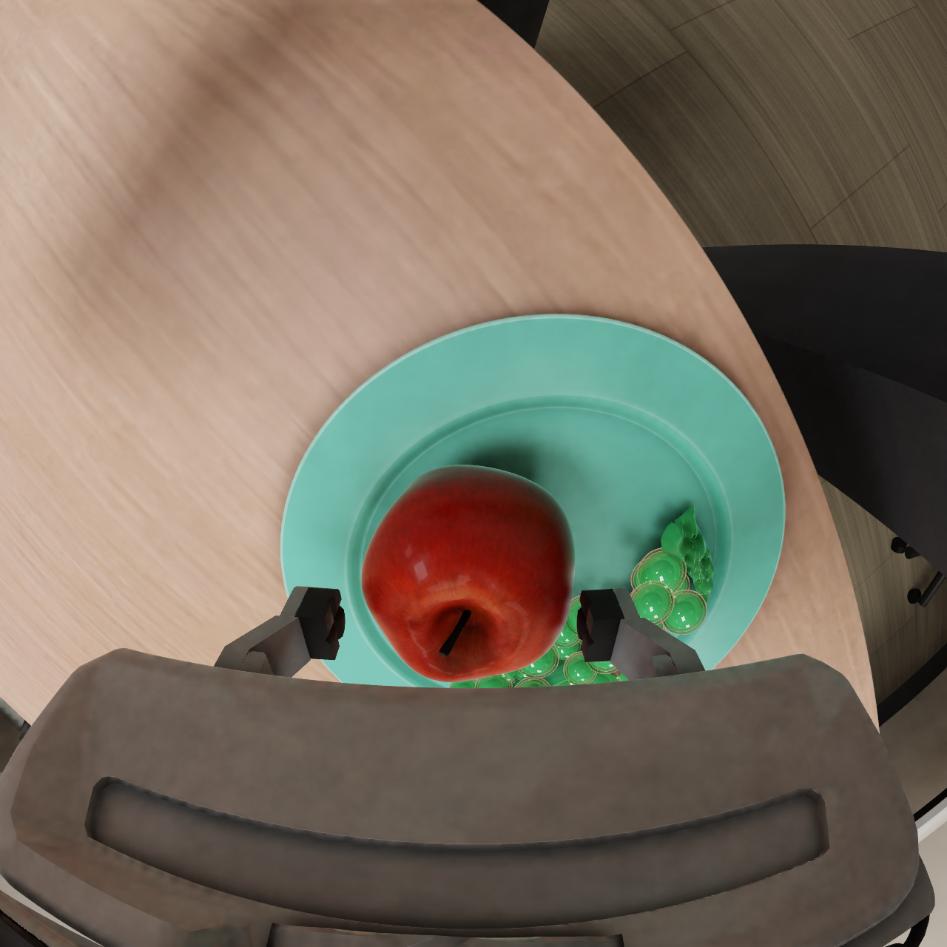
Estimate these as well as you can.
alignment offset from the gripper's centerline to the spot at (551, 140) = 3.3 centimeters right / 15.3 centimeters up.
fingertip plane to the spot at (551, 140) = 6.0 centimeters.
hand lateral shift for the spot at (225, 599) = 13.0 centimeters left.
the spot at (850, 436) distance along gripper axis = 10.8 centimeters.
forward gripper travel left to the spot at (225, 599) = 5.9 centimeters.
